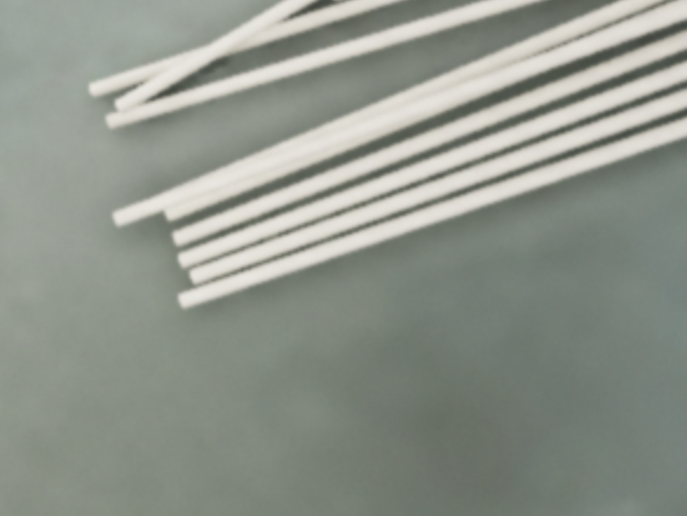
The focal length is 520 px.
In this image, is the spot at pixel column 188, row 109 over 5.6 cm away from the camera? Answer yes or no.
yes
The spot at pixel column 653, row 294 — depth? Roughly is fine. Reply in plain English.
12 cm, roughly.
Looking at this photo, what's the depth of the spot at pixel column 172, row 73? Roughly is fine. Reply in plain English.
Roughly 11 cm.
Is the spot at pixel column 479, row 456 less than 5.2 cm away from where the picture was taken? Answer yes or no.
no
